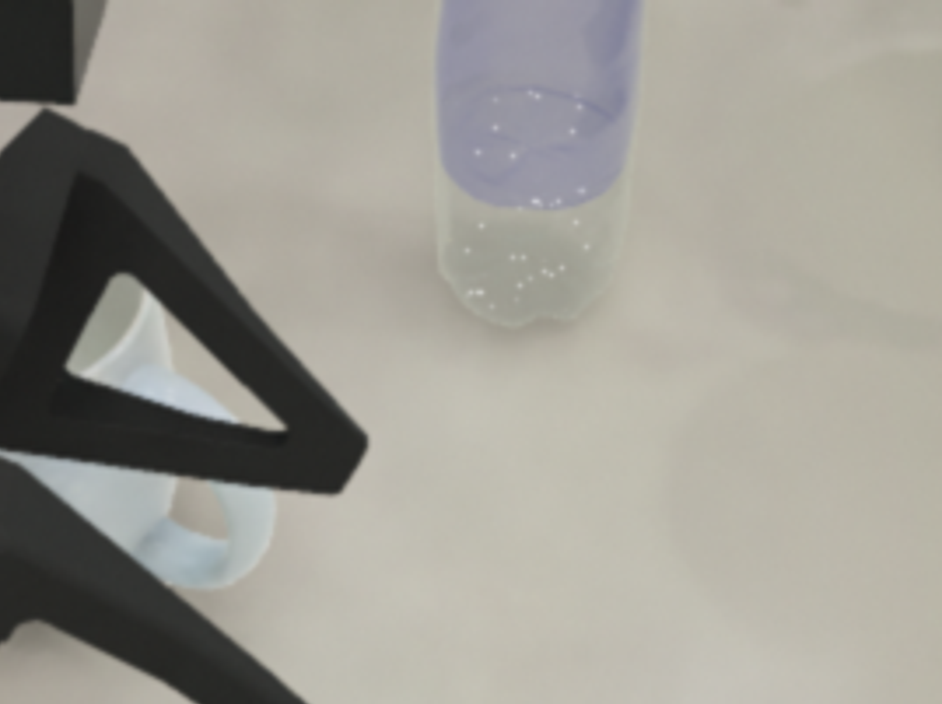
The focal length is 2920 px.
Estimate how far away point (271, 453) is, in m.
0.567
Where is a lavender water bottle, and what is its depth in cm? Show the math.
Location: (565, 173)
Edge pixels: (435, 162), (632, 162)
Size in the image = 632 - 435 = 197 px
True size ≈ 5.7 cm
Depth = focal length × true size / size in the image = 2920 × 5.7 / 197 = 84.5 cm
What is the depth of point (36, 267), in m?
0.508
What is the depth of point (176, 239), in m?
0.548
